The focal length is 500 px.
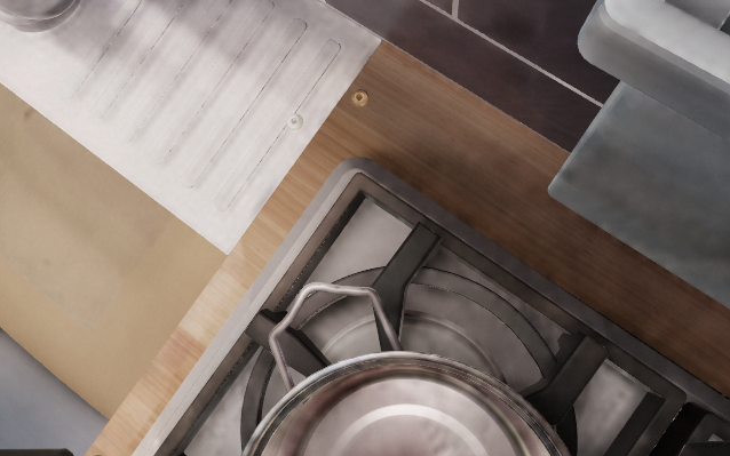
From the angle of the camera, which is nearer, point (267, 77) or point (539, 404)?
point (539, 404)

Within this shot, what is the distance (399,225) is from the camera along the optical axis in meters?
0.193

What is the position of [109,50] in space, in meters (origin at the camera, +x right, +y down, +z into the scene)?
(-0.118, -0.082, 0.232)

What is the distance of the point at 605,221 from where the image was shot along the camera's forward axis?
134mm

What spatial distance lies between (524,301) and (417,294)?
0.127 feet

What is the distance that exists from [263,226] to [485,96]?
105mm

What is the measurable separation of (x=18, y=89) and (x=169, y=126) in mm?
80

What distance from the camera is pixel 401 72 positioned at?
212mm

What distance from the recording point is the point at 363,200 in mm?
195

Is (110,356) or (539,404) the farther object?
(110,356)

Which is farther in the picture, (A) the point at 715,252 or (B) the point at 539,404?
(B) the point at 539,404

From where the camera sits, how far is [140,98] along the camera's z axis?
0.227 m

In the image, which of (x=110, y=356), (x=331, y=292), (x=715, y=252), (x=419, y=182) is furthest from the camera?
(x=110, y=356)

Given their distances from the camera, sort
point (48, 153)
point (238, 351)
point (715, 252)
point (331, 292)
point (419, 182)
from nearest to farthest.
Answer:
point (715, 252), point (331, 292), point (238, 351), point (419, 182), point (48, 153)

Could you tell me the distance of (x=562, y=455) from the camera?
12.8 centimetres

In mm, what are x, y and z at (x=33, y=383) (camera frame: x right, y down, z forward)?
(-199, 93, 302)

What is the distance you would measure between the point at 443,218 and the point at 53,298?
0.271 metres

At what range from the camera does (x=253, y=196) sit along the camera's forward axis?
21.5 centimetres

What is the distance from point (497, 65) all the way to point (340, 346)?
0.113 meters

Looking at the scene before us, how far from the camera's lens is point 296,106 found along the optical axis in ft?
0.708

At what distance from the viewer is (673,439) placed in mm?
166

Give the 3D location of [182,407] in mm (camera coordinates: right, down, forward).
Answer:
(-71, 70, 195)

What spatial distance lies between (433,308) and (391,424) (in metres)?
0.045
